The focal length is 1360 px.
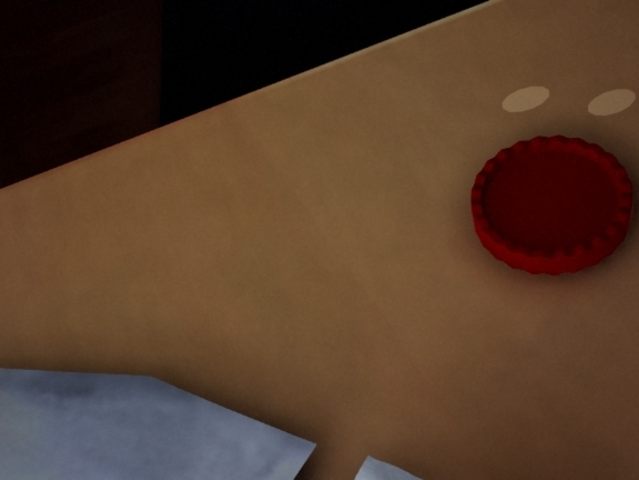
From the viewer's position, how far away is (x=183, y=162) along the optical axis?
312mm

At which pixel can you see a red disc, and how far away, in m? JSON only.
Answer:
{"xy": [554, 206], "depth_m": 0.280}

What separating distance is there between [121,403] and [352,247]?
0.202 ft

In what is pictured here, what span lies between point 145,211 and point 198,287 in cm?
2.6

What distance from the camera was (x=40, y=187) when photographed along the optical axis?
31.4cm

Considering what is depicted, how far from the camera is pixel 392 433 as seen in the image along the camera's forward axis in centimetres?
25.9

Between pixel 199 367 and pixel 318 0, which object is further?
pixel 318 0

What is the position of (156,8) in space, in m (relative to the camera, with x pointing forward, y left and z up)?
(1.494, 0.178, 0.253)

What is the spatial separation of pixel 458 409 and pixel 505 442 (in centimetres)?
1.1

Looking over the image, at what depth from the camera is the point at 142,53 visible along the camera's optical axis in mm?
1452

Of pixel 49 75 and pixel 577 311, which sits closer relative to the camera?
pixel 577 311

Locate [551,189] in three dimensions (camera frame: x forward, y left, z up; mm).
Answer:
(282, -48, 10)

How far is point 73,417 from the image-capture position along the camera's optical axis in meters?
0.257

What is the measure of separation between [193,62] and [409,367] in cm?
118.5

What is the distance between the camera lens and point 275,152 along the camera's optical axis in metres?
0.309

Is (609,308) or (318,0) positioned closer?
(609,308)

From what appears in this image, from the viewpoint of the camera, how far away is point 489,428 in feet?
0.839

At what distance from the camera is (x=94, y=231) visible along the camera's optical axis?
30.3 cm
